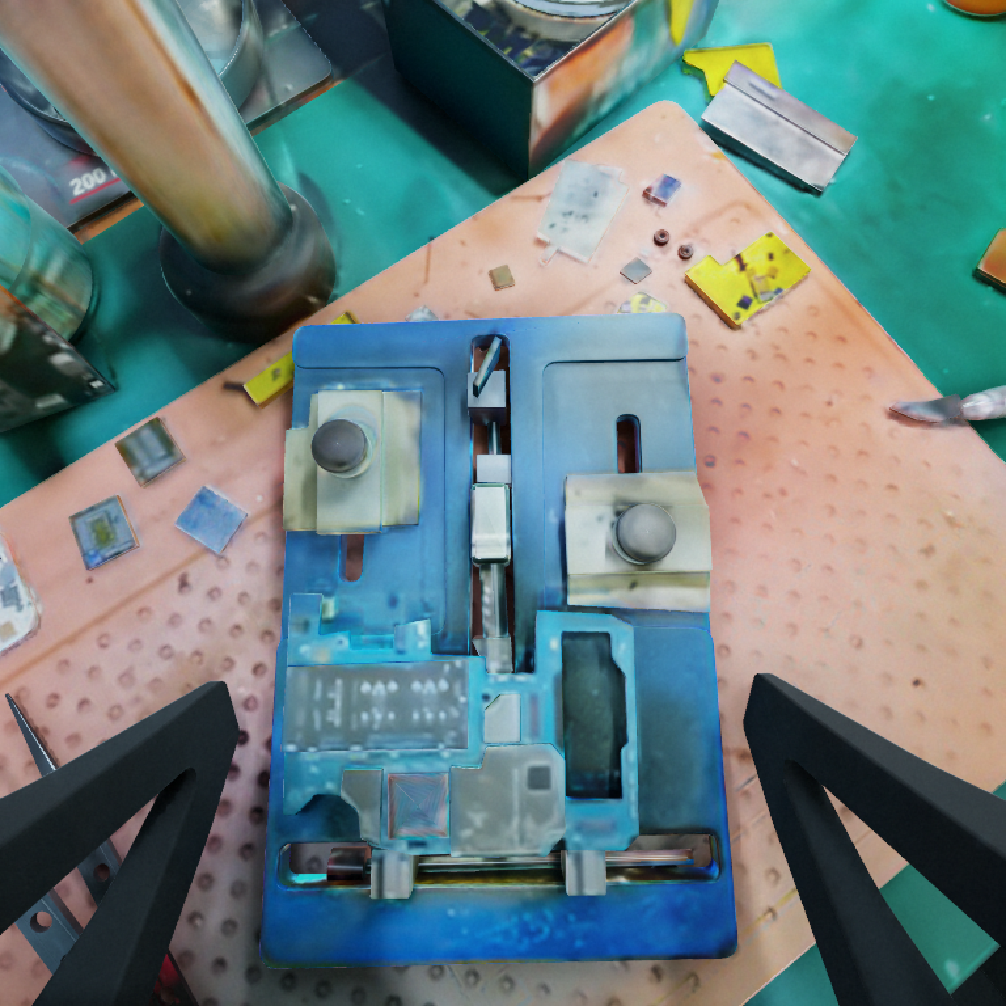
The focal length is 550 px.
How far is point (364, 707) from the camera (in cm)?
10.4
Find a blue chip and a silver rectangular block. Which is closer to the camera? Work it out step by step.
Blue chip: pixel (206, 510), depth ≈ 12.6 cm
Silver rectangular block: pixel (738, 101), depth ≈ 14.6 cm
Compare the depths: 12.6 < 14.6
Answer: blue chip
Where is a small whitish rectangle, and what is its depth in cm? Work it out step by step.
Location: (586, 204)
Edges: (548, 203), (609, 227)
Size in the image = √((609 − 548)² + (227 − 203)²) = 66 px
True size ≈ 1.6 cm
Depth = focal length × true size / size in the image = 550 × 1.6 / 66 = 13.3 cm
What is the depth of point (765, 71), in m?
0.150
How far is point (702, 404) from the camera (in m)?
0.132
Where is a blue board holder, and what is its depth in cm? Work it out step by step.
Location: (413, 687)
Edges: (484, 318), (498, 963)
Size in the image = √((498 − 484)² + (963 − 318)²) = 645 px
True size ≈ 13.1 cm
Depth = focal length × true size / size in the image = 550 × 13.1 / 645 = 11.2 cm
